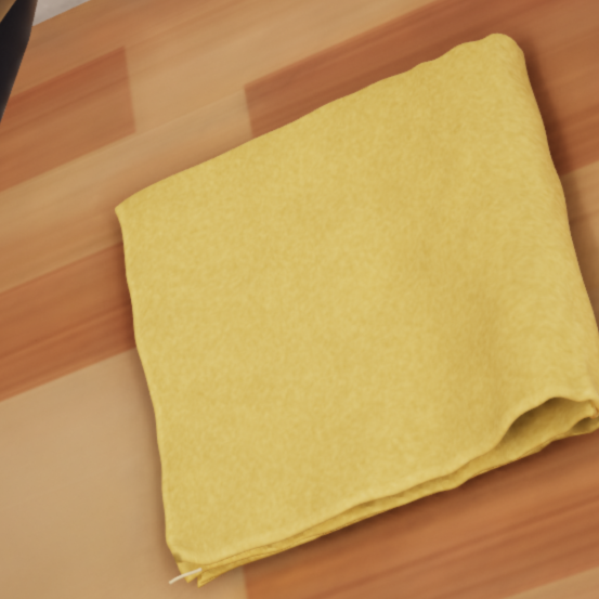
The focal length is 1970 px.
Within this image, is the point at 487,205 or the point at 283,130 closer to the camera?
the point at 487,205

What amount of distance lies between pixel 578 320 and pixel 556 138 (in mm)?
55

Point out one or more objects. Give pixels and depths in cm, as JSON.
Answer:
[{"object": "folded yellow cloth", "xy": [459, 348], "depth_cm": 40.9}]

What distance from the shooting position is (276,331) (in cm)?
43.5

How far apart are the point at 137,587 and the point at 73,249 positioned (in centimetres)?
9.3

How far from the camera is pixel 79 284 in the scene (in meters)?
0.48

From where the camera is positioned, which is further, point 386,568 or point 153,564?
point 153,564

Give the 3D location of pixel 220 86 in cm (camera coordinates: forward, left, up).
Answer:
(48.3, 1.9, 5.2)

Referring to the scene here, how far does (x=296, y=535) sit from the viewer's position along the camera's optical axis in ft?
1.36

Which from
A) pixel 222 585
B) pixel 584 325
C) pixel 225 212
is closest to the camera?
pixel 584 325

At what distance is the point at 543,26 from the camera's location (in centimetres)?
44.6

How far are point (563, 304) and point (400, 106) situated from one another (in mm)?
71

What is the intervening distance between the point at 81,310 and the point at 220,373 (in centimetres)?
5.1

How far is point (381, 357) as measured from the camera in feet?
1.38

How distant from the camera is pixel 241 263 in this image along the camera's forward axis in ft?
1.47

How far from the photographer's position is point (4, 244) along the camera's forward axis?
0.49 metres

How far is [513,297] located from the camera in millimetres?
399

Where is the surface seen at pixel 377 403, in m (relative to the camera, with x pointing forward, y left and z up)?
(0.415, -0.016, -0.022)
